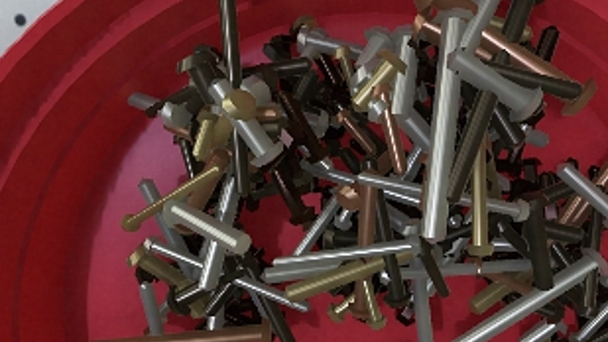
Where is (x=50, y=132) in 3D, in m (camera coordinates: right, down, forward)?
(-0.038, -0.005, 0.069)

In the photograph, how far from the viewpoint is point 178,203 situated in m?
0.07

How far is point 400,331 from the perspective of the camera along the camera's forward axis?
82 mm

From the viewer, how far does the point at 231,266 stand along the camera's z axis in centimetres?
7.4

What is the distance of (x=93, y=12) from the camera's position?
0.195 ft

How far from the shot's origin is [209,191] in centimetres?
6.8

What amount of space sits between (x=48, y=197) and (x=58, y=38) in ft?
0.10

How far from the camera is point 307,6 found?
7.2cm

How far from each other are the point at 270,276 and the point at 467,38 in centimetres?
4.6

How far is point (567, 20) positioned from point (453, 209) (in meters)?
0.03

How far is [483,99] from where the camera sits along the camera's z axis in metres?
0.05

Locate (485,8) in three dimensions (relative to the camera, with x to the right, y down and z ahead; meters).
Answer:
(0.024, -0.021, 0.054)

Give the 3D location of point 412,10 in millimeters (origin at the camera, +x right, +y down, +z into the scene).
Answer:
(19, -27, 73)

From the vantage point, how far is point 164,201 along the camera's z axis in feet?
0.23

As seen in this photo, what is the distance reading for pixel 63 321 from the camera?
88mm
